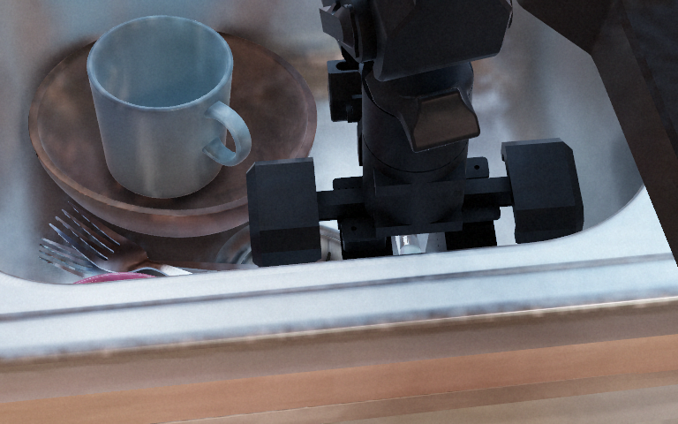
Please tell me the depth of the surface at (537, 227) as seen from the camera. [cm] around 91.4 centimeters
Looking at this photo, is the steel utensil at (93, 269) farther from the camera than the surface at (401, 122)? yes
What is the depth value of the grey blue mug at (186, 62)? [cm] around 108.5 centimeters
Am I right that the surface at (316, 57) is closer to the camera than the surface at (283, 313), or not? no
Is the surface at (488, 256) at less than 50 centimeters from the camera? no
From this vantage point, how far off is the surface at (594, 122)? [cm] around 95.1 centimeters
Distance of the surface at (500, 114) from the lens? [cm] around 112.3 centimeters
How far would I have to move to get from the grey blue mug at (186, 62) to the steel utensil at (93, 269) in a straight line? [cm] around 15.4 centimeters
